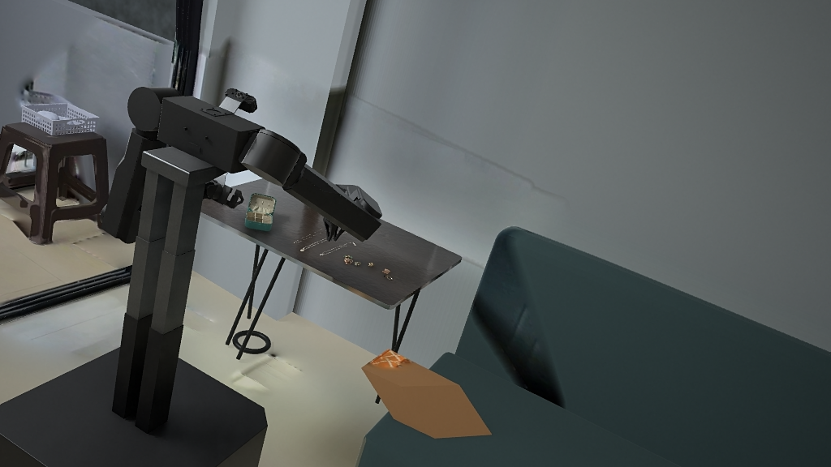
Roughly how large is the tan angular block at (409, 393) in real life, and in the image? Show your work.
Actual span ~ 48.4 cm
Opposite edges: (361, 368), (489, 434)
Span in the image = sqrt((489 - 361)**2 + (434 - 368)**2) = 144 px
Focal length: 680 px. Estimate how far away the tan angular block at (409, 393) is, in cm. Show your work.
Distance = focal length * actual span / span in the image = 680 * 48.4 / 144 = 228.6 cm
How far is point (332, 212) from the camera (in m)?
1.903
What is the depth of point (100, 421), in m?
2.004
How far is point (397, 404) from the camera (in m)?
2.189
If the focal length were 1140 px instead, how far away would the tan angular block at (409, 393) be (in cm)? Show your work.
Distance = focal length * actual span / span in the image = 1140 * 48.4 / 144 = 383.2 cm
